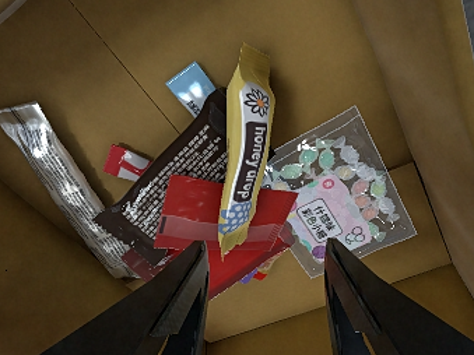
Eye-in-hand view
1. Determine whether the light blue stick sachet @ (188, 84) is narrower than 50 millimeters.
Yep
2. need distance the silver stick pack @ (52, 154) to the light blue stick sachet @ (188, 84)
Approx. 97 millimeters
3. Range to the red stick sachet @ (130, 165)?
Approx. 227 millimeters
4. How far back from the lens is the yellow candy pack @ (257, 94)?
Approx. 174 millimeters
